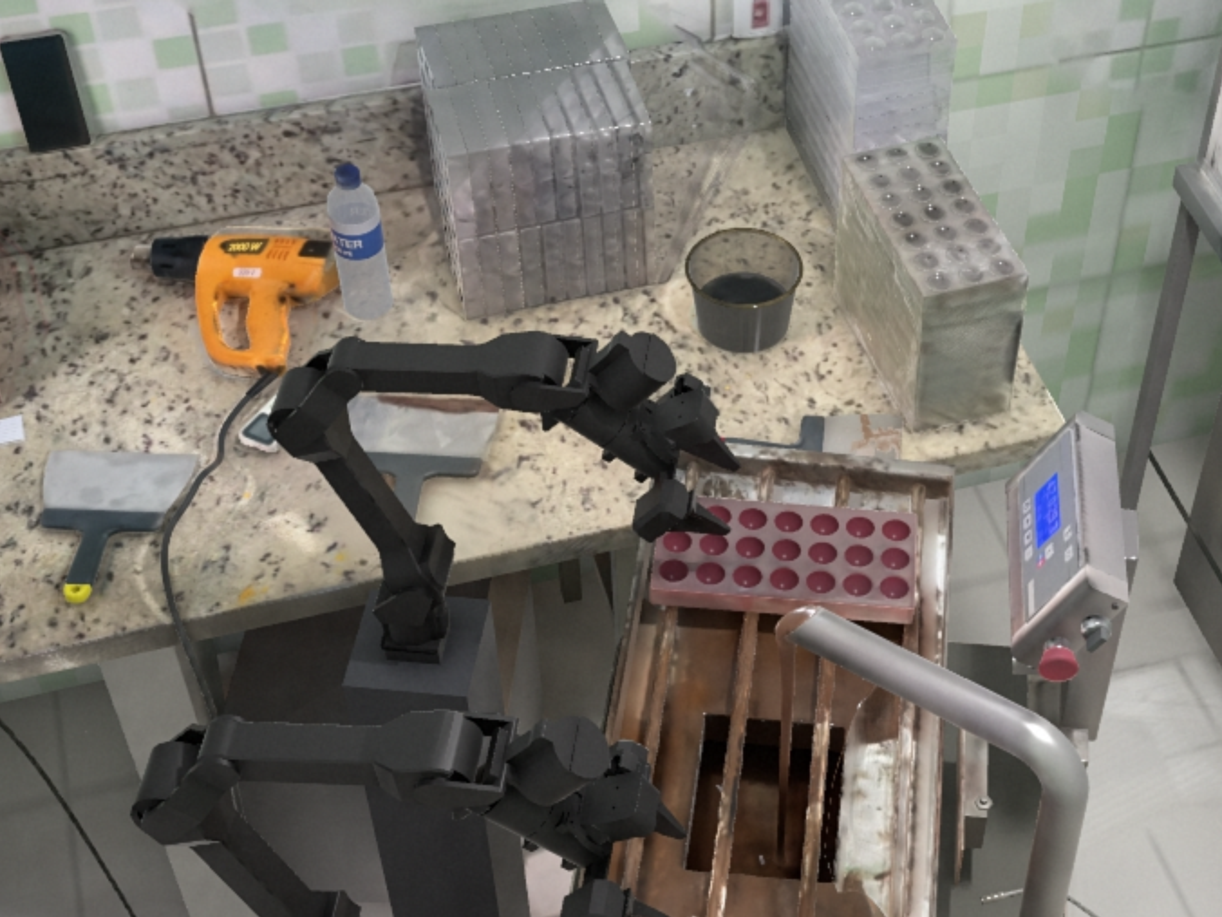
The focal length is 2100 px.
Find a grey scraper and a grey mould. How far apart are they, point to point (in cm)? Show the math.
Grey scraper: pixel (105, 482), depth: about 251.4 cm
Grey mould: pixel (539, 132), depth: about 256.8 cm
Offset in the image plane: about 66.6 cm
Depth offset = 256.8 - 251.4 = 5.4 cm
Straight-line distance = sqrt(offset in the image plane^2 + depth offset^2) = sqrt(66.6^2 + 5.4^2) = 66.8 cm
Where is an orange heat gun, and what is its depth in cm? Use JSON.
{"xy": [282, 272], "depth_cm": 270.2}
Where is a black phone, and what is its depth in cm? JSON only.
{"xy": [46, 91], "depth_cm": 261.8}
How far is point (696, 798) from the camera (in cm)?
220.6
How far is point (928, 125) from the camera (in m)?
2.758
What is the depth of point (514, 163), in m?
2.573
